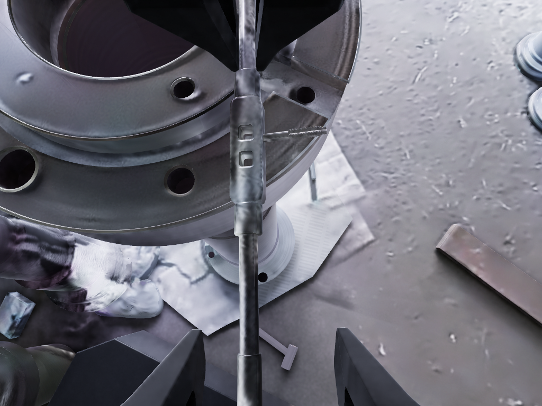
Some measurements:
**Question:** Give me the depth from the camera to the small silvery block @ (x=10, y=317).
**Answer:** about 1073 mm

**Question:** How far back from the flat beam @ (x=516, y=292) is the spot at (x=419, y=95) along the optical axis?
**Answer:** about 168 mm

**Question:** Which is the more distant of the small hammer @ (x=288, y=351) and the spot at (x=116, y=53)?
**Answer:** the small hammer @ (x=288, y=351)

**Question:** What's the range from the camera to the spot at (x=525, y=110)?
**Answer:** about 1260 mm

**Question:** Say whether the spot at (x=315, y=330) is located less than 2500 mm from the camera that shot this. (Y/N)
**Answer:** Y

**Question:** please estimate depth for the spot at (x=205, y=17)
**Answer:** about 98 mm

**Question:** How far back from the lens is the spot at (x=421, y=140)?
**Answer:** about 1234 mm

